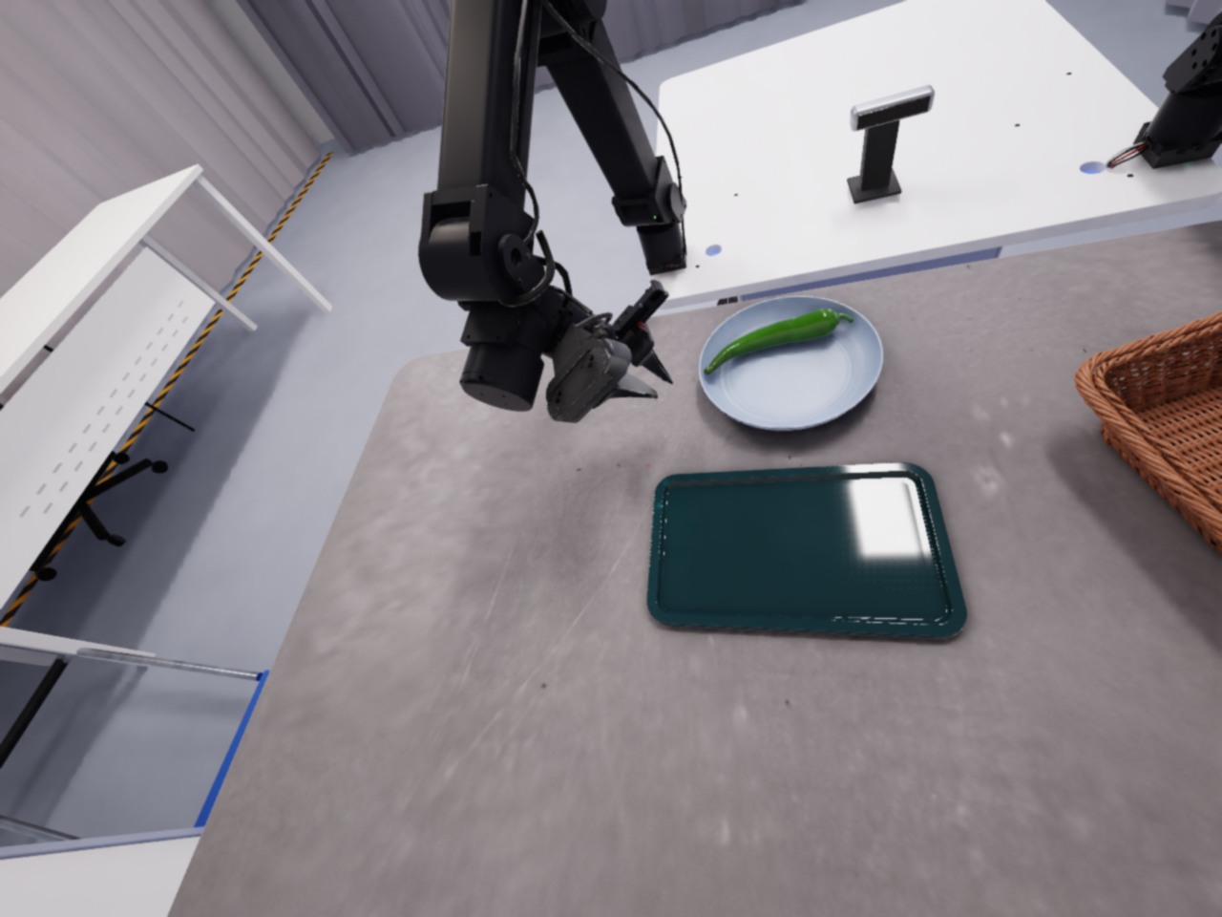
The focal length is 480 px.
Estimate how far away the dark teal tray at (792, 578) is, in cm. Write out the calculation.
Real span ≈ 16.5 cm
Edge pixels: (805, 633), (813, 467)
Span in the image = √((813 - 805)² + (633 - 467)²) = 166 px
Depth = focal length × real span / span in the image = 480 × 16.5 / 166 = 47.7 cm
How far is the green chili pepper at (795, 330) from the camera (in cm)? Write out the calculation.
Real span ≈ 15.5 cm
Edge pixels: (714, 358), (845, 314)
Span in the image = √((845 - 714)² + (358 - 314)²) = 138 px
Depth = focal length × real span / span in the image = 480 × 15.5 / 138 = 53.9 cm
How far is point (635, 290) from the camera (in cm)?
191.3
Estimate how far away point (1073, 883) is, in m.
0.308
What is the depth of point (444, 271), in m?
0.355
